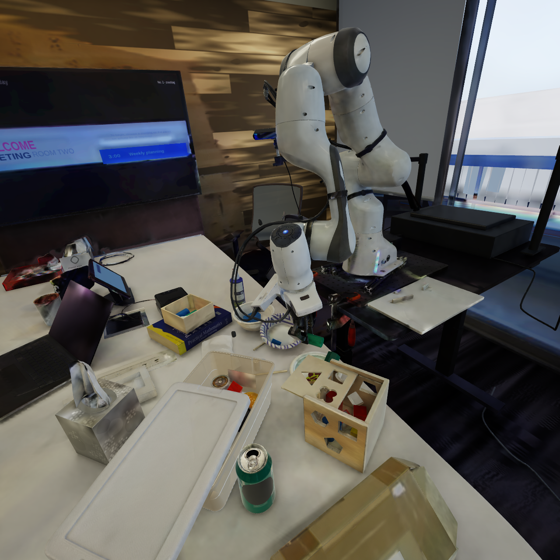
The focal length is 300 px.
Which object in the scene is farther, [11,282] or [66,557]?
[11,282]

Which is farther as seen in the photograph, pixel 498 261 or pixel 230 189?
pixel 230 189

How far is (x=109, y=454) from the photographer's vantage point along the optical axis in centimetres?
64.2

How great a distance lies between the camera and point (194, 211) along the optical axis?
2.142 meters

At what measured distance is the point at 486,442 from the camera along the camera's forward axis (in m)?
1.416

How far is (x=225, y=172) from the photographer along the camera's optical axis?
8.050ft

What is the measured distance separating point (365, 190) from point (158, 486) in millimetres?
909

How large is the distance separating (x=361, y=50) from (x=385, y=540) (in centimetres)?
86.6

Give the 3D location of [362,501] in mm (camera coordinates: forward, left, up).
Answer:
(460, -127, -343)

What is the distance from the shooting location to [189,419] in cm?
60.6

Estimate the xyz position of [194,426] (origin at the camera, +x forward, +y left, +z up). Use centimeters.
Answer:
(58.8, 16.9, -29.2)

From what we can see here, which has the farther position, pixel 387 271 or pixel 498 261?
pixel 498 261

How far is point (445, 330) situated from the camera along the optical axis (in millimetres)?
1615

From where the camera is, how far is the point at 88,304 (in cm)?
102.9

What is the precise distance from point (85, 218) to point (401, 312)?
1897 mm

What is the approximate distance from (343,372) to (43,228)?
1944 millimetres

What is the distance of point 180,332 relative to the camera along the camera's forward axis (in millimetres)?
1019
